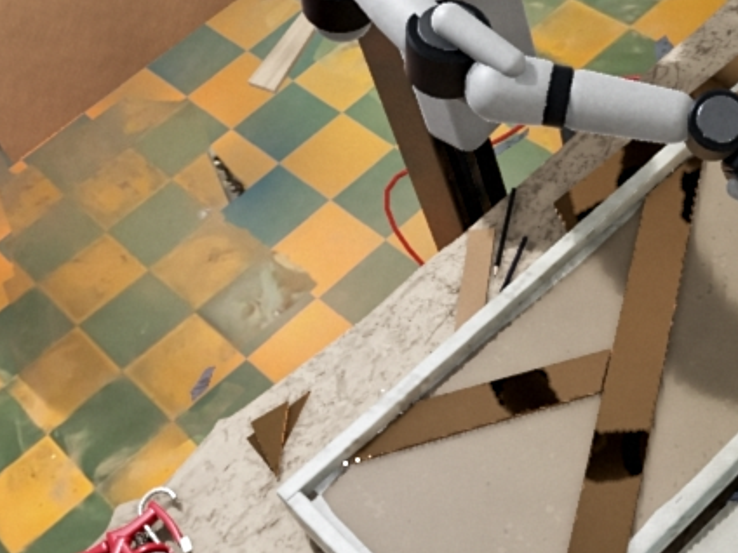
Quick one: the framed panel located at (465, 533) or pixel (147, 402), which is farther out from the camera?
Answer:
Pixel (147, 402)
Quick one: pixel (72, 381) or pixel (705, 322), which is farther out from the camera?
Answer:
Pixel (72, 381)
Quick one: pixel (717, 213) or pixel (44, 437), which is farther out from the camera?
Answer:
Pixel (44, 437)
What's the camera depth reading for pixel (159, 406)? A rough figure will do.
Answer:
3.0 m
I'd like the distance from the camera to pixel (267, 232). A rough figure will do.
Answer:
3.2 m
